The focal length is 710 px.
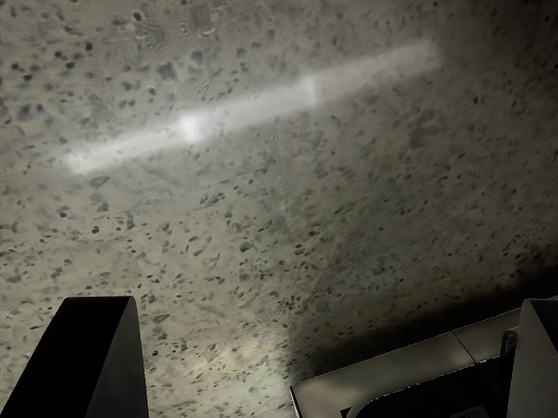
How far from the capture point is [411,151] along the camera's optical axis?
318 mm

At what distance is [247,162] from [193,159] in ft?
0.076

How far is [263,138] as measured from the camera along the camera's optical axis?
0.292 m

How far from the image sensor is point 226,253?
0.327 metres

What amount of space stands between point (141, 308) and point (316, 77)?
137mm

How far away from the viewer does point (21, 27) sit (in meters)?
0.238

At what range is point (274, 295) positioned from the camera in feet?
1.158

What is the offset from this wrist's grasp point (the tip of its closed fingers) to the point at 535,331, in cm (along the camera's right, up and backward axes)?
(2.1, 0.5, 1.1)

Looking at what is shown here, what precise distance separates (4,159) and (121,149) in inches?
1.68

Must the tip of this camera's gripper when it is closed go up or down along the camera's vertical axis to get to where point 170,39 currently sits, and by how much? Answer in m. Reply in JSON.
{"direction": "up", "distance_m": 0.079}

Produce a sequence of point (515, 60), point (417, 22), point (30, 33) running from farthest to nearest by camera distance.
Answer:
point (515, 60) > point (417, 22) > point (30, 33)

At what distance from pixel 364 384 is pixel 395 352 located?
0.086 ft

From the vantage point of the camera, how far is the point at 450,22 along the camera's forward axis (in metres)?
0.281

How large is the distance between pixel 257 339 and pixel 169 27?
179 millimetres

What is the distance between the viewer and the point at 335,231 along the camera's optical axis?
1.105 feet

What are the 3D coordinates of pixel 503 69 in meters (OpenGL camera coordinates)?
(0.096, 0.060, -0.303)

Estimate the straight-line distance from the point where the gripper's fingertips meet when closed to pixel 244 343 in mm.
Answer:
292

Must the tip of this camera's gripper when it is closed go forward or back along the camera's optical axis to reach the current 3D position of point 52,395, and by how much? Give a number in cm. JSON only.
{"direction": "back", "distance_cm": 2.1}

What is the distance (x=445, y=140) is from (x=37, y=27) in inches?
6.99

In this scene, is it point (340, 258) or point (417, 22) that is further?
point (340, 258)

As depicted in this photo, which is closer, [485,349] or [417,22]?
[417,22]

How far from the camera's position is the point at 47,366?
66 millimetres

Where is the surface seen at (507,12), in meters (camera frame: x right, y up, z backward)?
(0.092, 0.080, -0.285)

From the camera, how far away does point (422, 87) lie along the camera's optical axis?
0.976 ft

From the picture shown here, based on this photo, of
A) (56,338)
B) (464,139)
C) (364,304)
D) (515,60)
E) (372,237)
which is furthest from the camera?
(364,304)

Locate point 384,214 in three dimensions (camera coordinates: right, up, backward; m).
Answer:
(0.051, -0.003, -0.339)

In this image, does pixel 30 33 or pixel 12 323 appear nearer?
pixel 30 33
